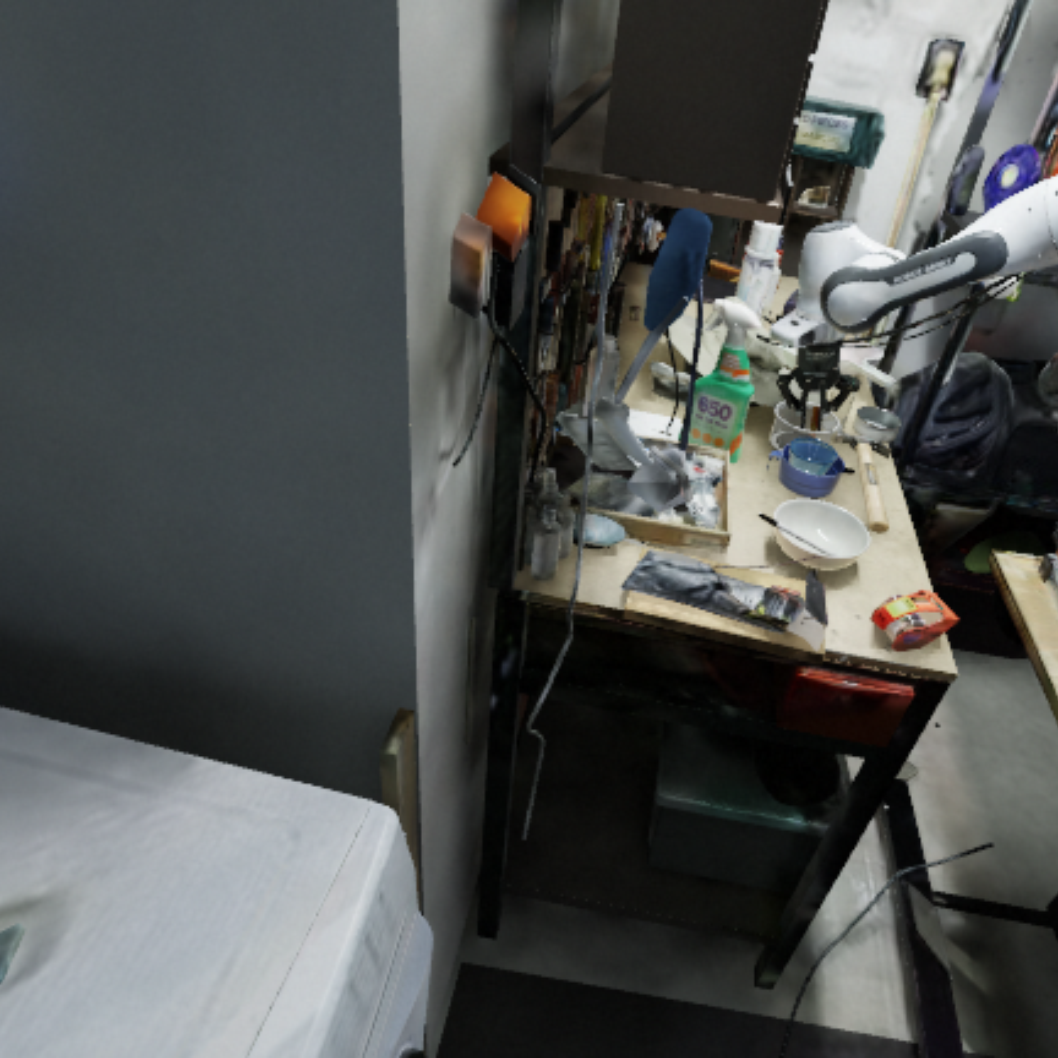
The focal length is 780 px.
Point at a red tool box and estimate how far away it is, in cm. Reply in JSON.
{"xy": [821, 709], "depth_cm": 106.8}
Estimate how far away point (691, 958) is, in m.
1.599
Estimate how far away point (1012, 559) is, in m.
1.446
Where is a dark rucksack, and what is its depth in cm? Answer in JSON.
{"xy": [985, 397], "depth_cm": 193.6}
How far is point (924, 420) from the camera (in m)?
1.939
